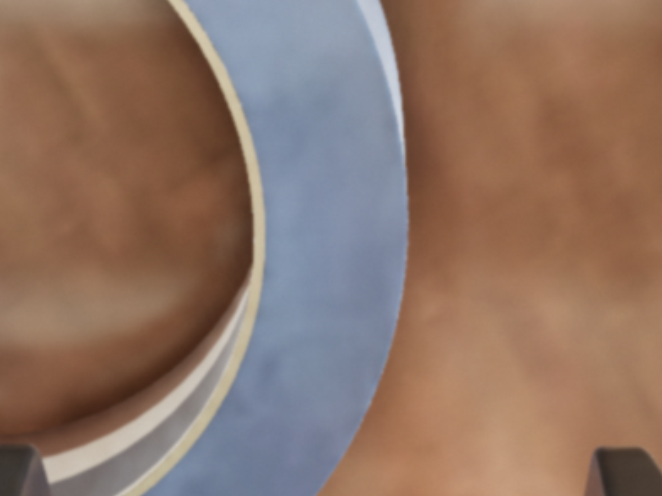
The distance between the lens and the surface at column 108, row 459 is 156mm.
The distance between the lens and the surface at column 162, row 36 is 152mm.
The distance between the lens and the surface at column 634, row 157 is 156mm.
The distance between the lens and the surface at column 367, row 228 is 130mm.
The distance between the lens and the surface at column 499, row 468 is 172mm.
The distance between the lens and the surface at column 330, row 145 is 127mm.
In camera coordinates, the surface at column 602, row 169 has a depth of 156mm.
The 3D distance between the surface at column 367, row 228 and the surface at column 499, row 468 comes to 55mm.
